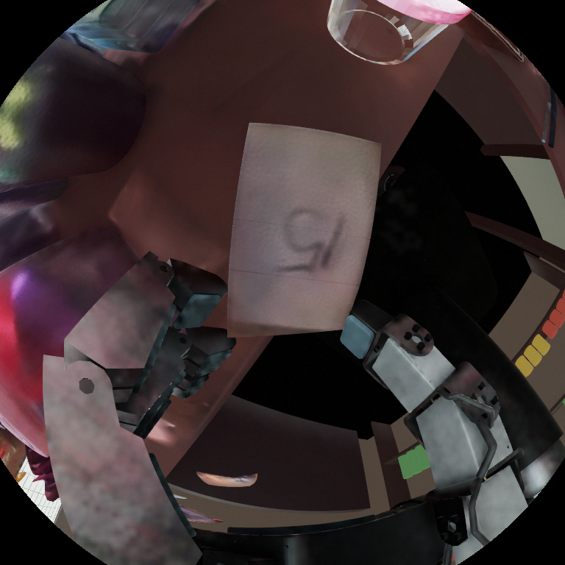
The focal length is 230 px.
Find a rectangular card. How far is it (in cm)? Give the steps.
Pixel: (287, 282)
Opposite edges: (232, 228), (369, 245)
Span in pixels = sqrt((369 - 232)^2 + (245 - 228)^2) = 138 px
Real span ≈ 6.3 cm
Distance = focal length * real span / span in pixels = 230 * 6.3 / 138 = 10.5 cm
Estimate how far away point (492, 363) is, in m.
0.271
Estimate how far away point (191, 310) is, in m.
0.094
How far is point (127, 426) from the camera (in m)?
0.066
